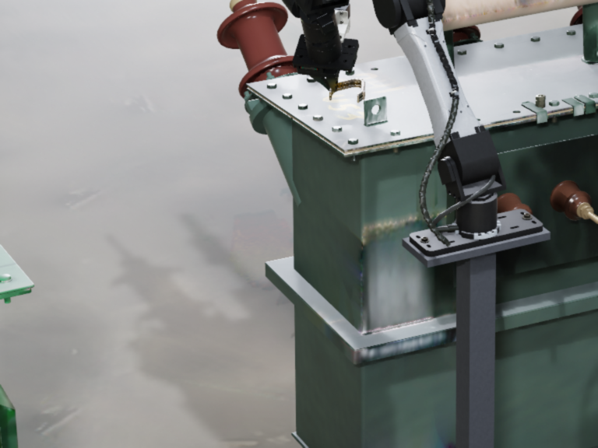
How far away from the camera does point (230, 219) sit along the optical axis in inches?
219.25

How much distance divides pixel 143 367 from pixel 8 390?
0.916 feet

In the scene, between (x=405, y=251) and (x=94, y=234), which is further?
(x=94, y=234)

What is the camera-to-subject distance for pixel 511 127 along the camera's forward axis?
407.9cm

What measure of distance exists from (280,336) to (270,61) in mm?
898

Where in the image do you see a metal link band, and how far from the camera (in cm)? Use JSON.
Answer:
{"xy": [360, 94], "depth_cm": 405.9}

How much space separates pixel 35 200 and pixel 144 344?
784mm

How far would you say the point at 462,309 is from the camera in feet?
12.21

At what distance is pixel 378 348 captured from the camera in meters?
4.08

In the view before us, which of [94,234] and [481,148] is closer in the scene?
[481,148]

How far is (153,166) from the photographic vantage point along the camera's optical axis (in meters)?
5.85

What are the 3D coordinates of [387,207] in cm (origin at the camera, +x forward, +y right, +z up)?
(403.5, 14.7, 2.8)

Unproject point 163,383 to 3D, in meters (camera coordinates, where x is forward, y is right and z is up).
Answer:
(4.881, -0.273, -0.323)

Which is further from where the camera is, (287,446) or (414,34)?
(287,446)

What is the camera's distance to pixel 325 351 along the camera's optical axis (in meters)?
4.28

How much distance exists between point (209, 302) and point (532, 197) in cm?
130.1

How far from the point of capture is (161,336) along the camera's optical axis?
5064 millimetres

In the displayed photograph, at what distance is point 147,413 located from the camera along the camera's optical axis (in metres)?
4.78
